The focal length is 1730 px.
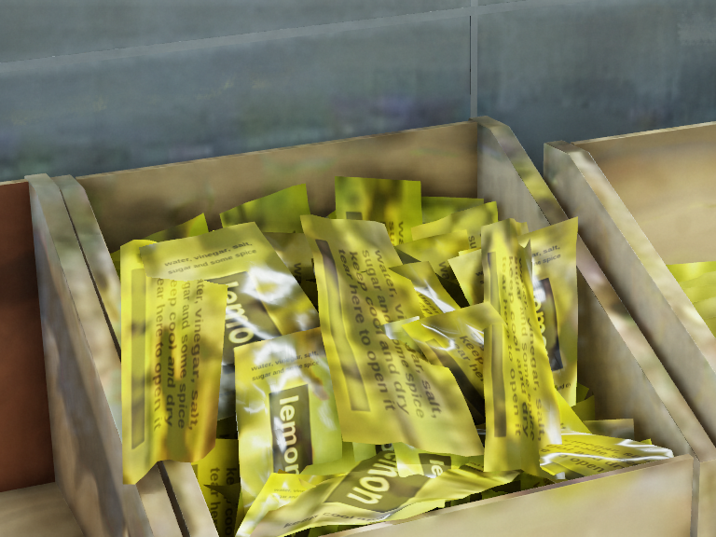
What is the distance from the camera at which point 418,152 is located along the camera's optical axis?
62.5cm

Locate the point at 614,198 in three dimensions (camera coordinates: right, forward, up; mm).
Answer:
(86, 580, 23)

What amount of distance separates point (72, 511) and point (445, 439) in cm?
14.9

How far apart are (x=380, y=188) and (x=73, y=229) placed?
114 mm

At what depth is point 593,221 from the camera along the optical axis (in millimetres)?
584

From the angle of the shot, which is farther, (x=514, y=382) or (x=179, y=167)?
(x=179, y=167)

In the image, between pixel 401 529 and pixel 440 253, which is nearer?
pixel 401 529

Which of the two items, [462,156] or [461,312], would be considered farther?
[462,156]

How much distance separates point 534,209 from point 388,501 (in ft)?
0.461

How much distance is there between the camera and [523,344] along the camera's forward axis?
0.540 meters

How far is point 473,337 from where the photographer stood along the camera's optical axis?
0.535 m

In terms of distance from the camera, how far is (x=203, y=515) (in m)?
0.483

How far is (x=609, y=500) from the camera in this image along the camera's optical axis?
520mm

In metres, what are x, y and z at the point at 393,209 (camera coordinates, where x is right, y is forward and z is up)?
(0.013, 0.614, 0.021)

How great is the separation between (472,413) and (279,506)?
73 millimetres

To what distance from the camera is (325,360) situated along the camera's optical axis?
530mm

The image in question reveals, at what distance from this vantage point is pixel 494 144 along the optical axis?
620mm
